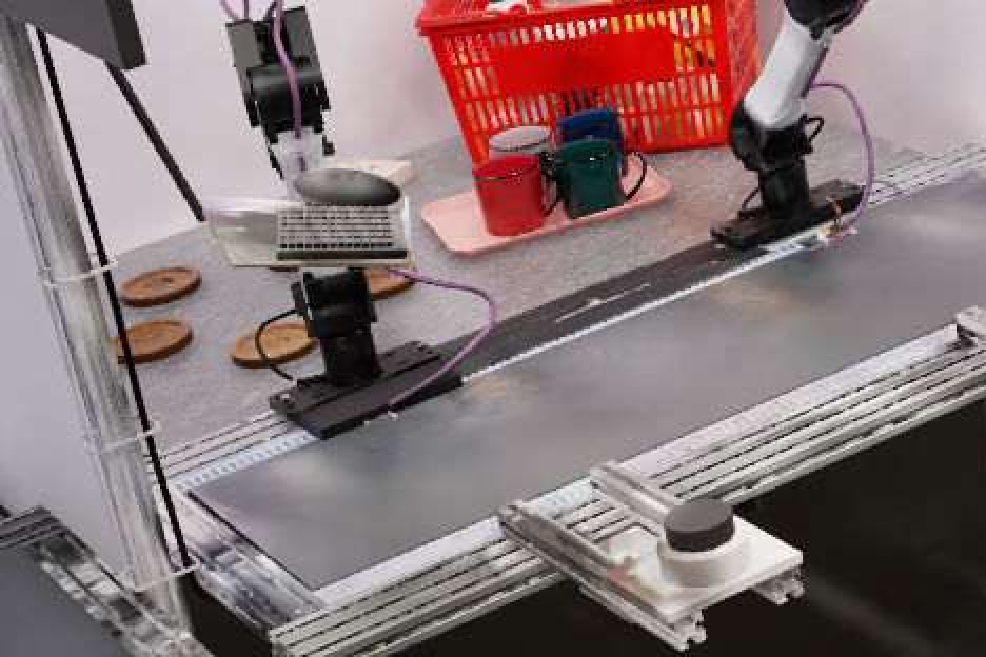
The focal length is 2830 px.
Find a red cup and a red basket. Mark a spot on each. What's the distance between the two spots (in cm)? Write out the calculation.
Red cup: at (519, 188), depth ≈ 365.8 cm
Red basket: at (738, 55), depth ≈ 388.8 cm
Offset in the image plane ≈ 34.5 cm
Depth offset = 388.8 − 365.8 = 23.0 cm
Distance = √(offset in the image plane² + depth offset²) = √(34.5² + 23.0²) = 41.5 cm
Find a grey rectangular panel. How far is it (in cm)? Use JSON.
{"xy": [308, 236], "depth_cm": 262.6}
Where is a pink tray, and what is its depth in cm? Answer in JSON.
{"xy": [454, 222], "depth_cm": 377.9}
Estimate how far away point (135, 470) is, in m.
2.879
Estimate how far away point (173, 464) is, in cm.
320.4
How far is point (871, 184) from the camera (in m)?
3.478
